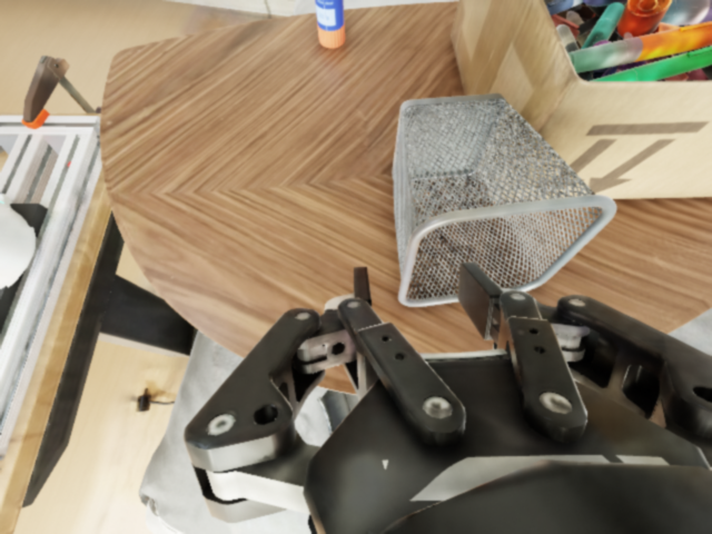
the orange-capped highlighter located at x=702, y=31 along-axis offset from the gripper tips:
10.1 cm
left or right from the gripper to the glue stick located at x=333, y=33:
Left
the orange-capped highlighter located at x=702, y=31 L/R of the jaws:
Right
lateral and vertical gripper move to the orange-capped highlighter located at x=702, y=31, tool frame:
Right 20.2 cm / up 13.3 cm
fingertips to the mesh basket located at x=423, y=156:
Right 0.7 cm / up 6.0 cm / forward 2.8 cm
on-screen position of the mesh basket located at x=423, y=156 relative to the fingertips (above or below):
Above
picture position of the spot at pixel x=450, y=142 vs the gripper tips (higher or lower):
Higher
